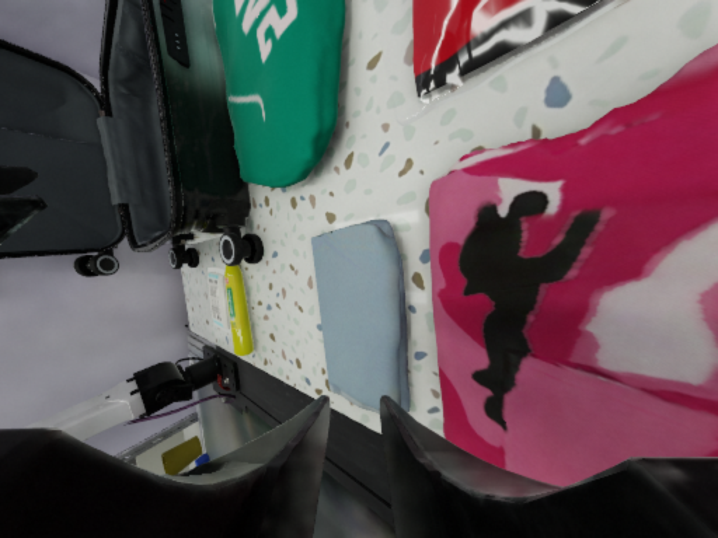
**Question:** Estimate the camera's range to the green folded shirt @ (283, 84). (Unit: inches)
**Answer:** 8.6

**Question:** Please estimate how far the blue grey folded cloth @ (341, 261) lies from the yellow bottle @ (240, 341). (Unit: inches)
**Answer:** 12.1

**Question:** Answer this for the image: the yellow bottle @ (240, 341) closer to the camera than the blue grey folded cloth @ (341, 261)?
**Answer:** no

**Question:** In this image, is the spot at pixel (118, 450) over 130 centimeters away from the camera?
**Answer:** no

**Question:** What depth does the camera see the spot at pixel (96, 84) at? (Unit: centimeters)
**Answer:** 56.2

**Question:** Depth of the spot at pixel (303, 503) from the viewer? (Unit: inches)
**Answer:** 2.4

